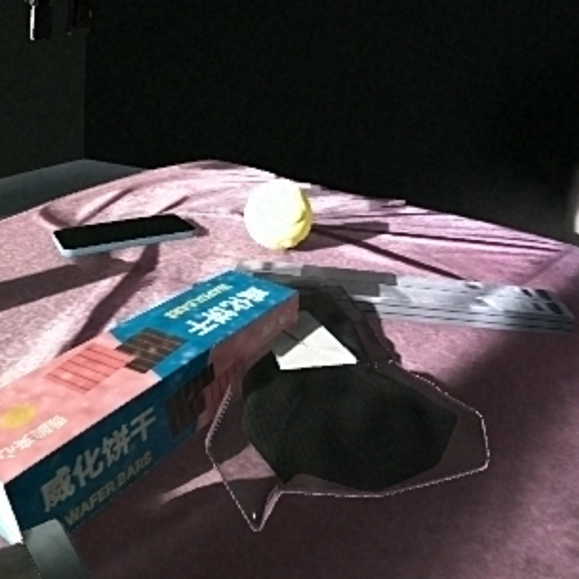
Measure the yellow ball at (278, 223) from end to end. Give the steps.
Real span: about 6.6 cm
Endpoints: (278, 181), (278, 249)
Span in the image = 249 - 181 = 68 px
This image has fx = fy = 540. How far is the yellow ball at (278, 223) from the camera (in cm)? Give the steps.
Distance from the camera = focal length * real span / span in the image = 540 * 6.6 / 68 = 52.4 cm
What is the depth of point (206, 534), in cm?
21.8
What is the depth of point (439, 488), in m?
0.262
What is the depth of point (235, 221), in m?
0.622
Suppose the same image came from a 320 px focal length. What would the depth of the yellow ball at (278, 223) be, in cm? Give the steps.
Distance from the camera = focal length * real span / span in the image = 320 * 6.6 / 68 = 31.1 cm
